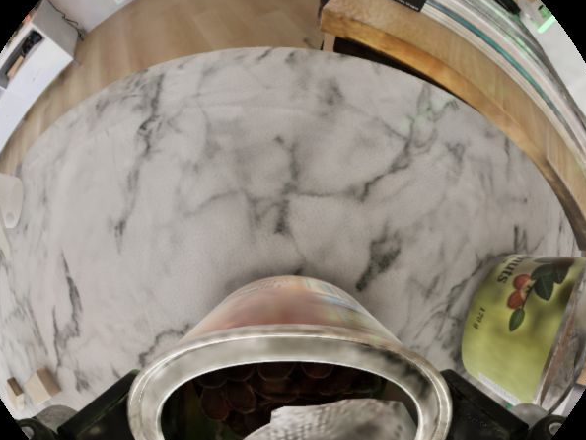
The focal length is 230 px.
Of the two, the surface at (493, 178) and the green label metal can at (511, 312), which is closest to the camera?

green label metal can at (511, 312)

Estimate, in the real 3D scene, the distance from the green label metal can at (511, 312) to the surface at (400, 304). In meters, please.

0.058

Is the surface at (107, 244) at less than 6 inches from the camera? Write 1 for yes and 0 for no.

1

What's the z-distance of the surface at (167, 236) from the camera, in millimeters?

98

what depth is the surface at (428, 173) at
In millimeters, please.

102

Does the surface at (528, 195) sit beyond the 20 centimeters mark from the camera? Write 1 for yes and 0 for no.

0

